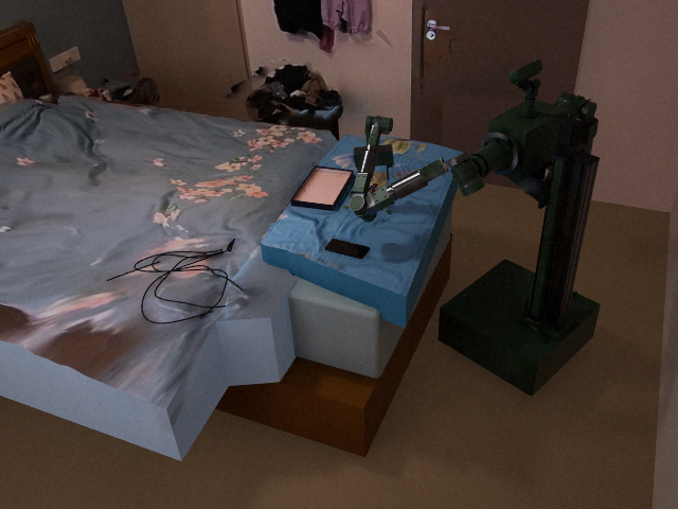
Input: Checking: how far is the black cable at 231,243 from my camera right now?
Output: 2.74 meters.
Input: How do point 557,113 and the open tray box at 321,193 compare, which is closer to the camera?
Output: Point 557,113.
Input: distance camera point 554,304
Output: 2.79 meters.
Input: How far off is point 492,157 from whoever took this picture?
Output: 2.39 meters.
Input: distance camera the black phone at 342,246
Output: 2.59 meters.
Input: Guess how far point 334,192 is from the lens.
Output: 2.93 meters.
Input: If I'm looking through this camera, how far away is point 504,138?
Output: 2.43 meters.
